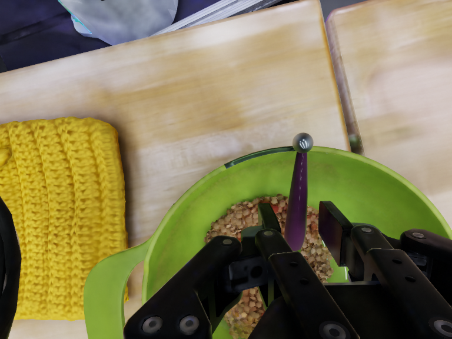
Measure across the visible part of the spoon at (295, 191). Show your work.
True span ≈ 1.1 cm
Opposite edges: (289, 191), (307, 192)
Span in pixels = √((307 - 289)² + (192 - 191)²) = 18 px
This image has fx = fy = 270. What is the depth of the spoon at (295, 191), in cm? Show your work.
Depth = focal length × true span / span in pixels = 270 × 1.1 / 18 = 16.5 cm
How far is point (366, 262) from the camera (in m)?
0.100
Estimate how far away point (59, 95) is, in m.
0.249
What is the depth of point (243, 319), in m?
0.228
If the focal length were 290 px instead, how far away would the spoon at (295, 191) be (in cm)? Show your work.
Depth = focal length × true span / span in pixels = 290 × 1.1 / 18 = 17.7 cm
